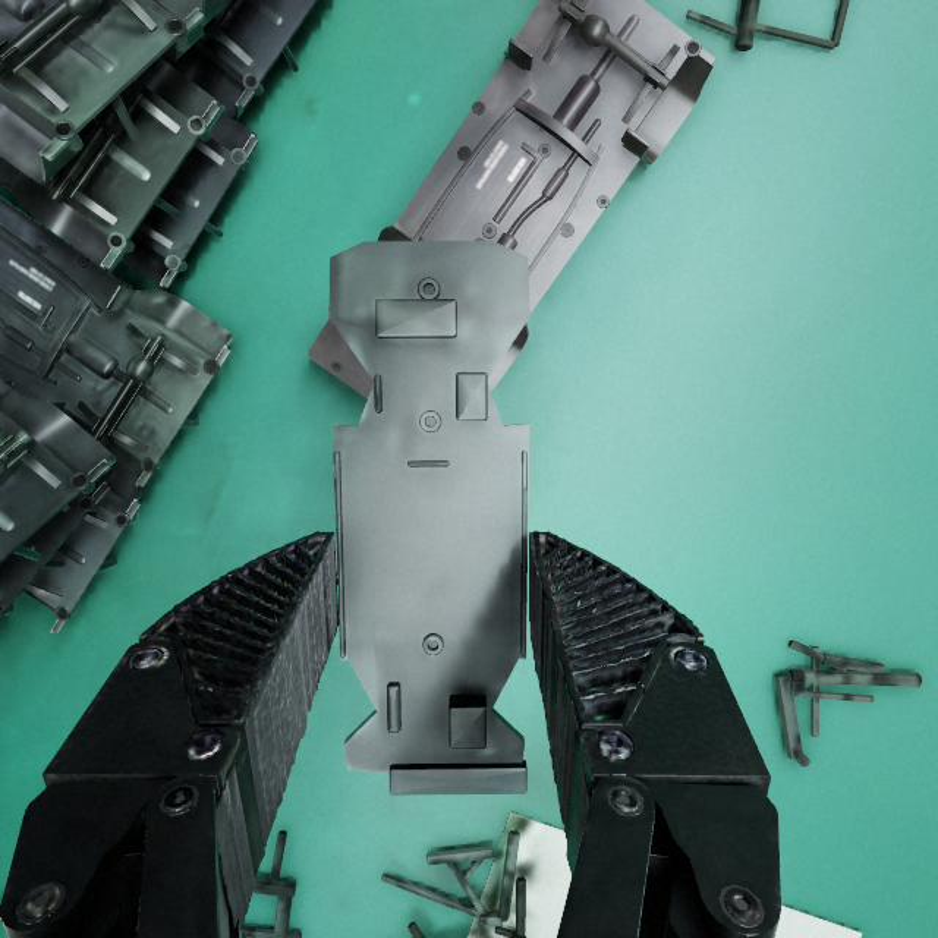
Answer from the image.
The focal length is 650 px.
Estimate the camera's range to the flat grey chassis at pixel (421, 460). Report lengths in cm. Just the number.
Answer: 15.4
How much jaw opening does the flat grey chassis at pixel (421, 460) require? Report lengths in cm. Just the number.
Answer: 4.6
